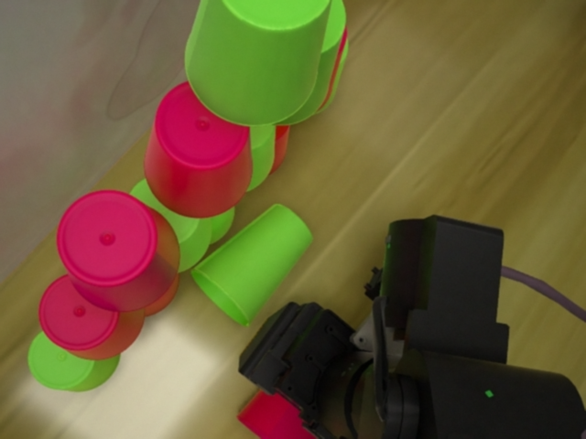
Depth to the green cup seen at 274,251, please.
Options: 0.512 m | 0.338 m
0.512 m
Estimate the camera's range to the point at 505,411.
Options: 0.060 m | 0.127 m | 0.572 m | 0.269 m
0.269 m
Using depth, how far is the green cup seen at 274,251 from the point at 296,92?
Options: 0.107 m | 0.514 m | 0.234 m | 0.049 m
0.234 m
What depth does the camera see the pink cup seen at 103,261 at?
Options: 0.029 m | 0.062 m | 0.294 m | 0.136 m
0.294 m
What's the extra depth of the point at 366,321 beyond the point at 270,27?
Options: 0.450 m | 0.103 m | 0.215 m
0.215 m
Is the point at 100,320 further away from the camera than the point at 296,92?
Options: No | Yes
Yes
